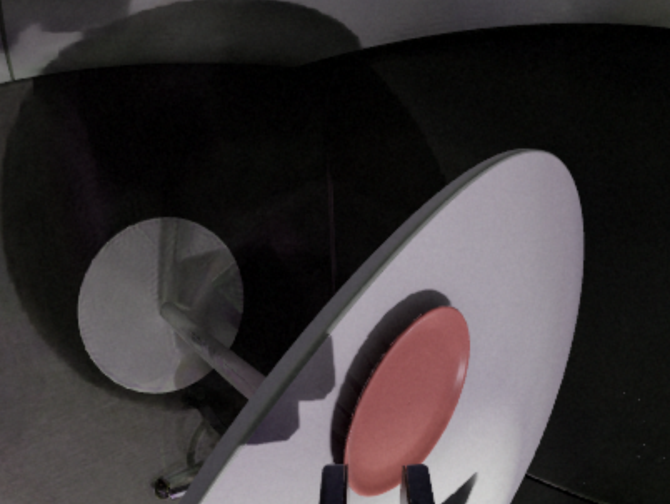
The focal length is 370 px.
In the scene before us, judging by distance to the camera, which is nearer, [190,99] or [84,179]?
[84,179]

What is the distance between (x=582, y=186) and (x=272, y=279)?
43.54 inches

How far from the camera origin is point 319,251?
1.558 metres

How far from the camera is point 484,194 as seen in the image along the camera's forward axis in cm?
18.6

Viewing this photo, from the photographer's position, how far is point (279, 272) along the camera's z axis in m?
1.429

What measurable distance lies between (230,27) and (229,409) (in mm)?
1314

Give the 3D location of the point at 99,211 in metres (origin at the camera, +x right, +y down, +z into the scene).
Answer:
(-0.678, -0.126, 0.919)

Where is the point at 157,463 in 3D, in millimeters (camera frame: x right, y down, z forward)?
(-688, 781, 1139)

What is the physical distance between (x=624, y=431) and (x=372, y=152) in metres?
1.287

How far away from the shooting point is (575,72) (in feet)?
2.447

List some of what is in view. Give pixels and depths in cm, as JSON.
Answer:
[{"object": "pink plate", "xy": [415, 374], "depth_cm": 16.1}]

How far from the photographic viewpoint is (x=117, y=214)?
3.153 feet

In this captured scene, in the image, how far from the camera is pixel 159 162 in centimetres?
102.4

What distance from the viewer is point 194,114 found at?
3.507 ft

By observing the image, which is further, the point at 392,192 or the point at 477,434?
the point at 392,192

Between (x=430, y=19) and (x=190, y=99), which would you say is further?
(x=190, y=99)

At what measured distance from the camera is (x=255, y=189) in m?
1.289

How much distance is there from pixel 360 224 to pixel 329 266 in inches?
10.67
